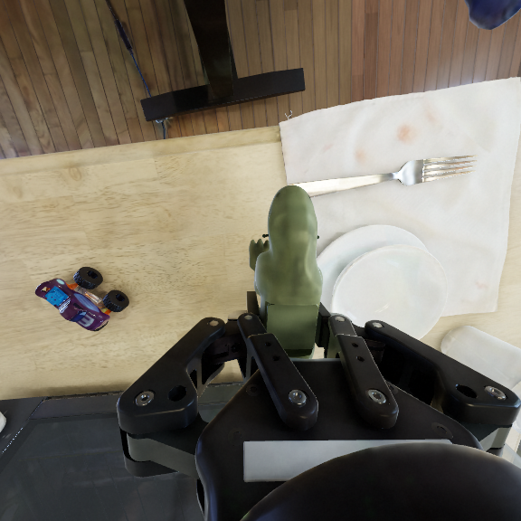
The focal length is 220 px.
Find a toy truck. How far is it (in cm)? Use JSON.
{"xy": [80, 307], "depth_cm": 24.0}
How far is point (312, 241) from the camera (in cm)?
12.7
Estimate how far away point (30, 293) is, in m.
0.279
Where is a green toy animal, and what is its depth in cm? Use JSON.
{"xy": [283, 260], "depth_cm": 12.4}
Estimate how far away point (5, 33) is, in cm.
89.3
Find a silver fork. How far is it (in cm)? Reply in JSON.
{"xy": [410, 173], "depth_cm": 25.9}
